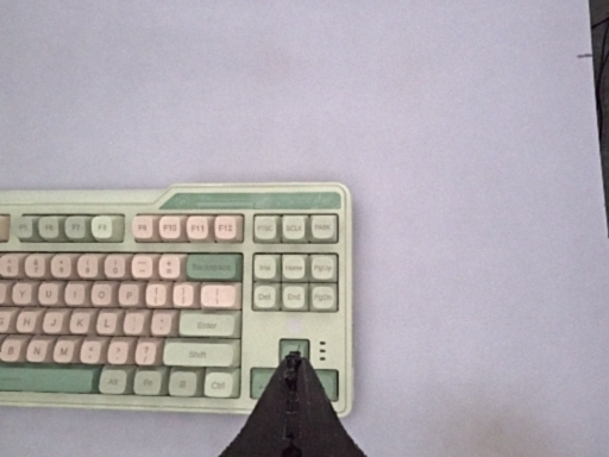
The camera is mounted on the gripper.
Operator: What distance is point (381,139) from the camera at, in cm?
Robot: 29.2 centimeters
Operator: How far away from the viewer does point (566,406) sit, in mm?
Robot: 252 millimeters
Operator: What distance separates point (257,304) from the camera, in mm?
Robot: 246 millimeters
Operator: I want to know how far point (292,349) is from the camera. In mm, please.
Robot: 242 millimeters
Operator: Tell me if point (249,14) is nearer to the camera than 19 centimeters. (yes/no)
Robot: no
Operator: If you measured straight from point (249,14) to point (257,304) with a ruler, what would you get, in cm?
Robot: 24.3 centimeters
